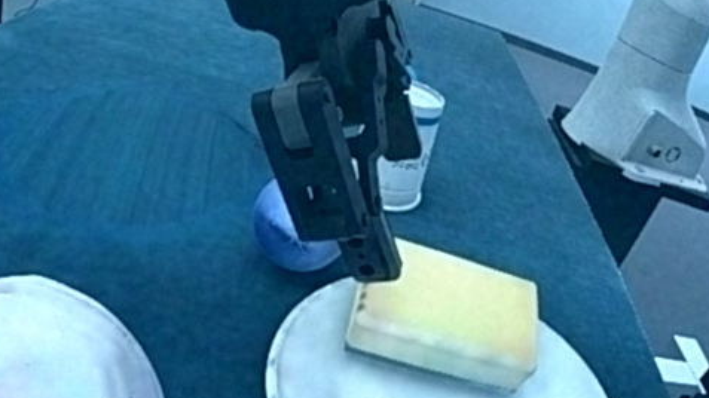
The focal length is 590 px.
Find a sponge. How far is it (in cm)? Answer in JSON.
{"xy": [434, 325], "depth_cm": 31.3}
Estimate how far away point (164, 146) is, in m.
0.432
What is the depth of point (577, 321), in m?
0.429
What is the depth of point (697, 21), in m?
0.625
